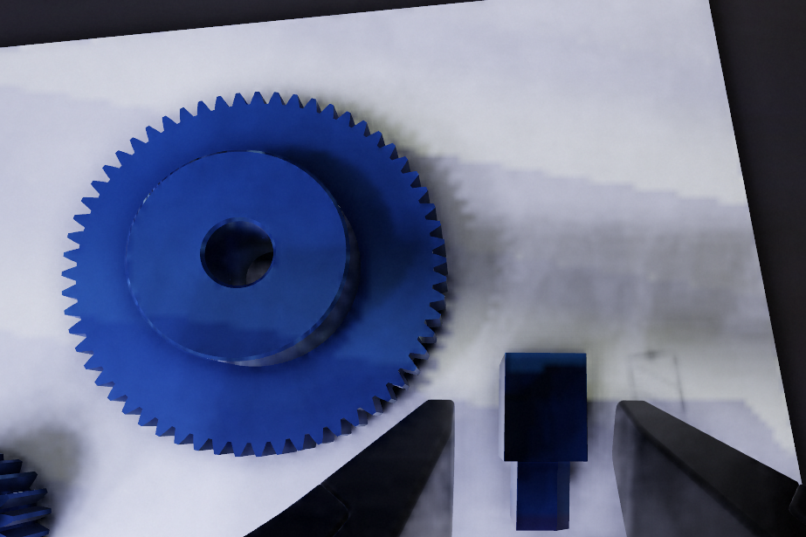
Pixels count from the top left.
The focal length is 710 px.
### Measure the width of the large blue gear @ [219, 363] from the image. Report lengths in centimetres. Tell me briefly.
6.3 centimetres or so.

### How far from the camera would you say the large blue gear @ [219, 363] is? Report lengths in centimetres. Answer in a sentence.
It's 11.5 centimetres away.

